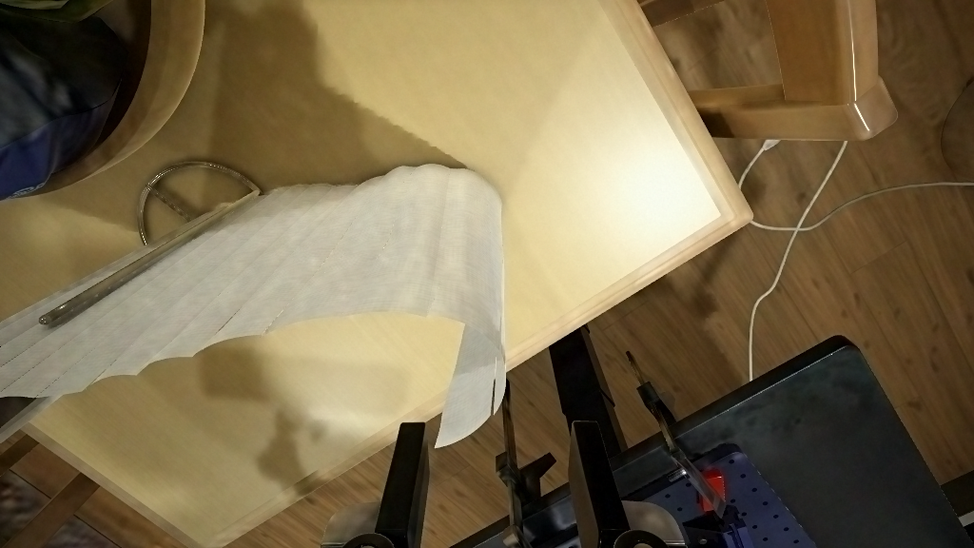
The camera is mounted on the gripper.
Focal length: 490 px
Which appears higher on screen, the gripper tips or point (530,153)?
point (530,153)
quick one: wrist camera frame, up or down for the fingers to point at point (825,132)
up
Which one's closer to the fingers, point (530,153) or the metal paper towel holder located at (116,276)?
the metal paper towel holder
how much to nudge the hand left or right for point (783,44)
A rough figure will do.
20 cm right
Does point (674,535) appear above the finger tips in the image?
no
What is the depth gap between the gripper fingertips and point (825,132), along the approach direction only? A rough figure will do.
24 cm
